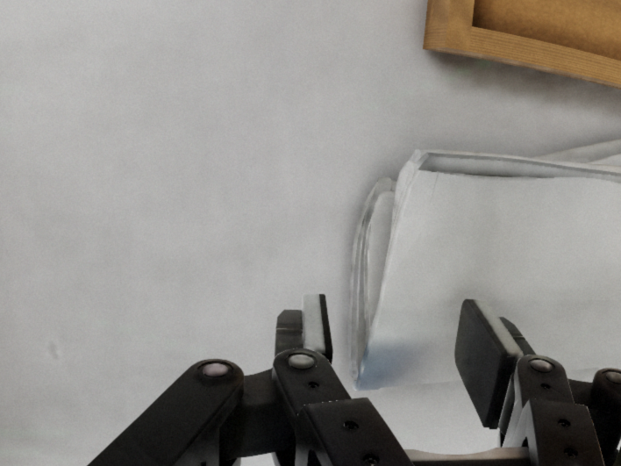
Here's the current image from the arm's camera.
- Guess how far pixel [567, 25] is from the lens.
A: 11.0 centimeters
B: 18.3 centimeters
- B
- How far is pixel [503, 24] located from pixel [413, 215]?
A: 7.8 centimeters
B: 5.0 centimeters
- A
- Estimate the real-world distance between pixel [259, 335] and pixel [217, 6].
A: 3.3 centimeters
B: 1.7 centimeters
C: 12.1 centimeters
D: 6.3 centimeters
- C
- Find the distance between pixel [503, 24] and the camera.
A: 18.2 centimeters
B: 11.6 centimeters
C: 28.5 centimeters
D: 44.6 centimeters
- A
- How much distance lies between pixel [517, 174] and pixel [181, 305], point to point?
A: 7.1 centimeters
B: 12.8 centimeters
- B
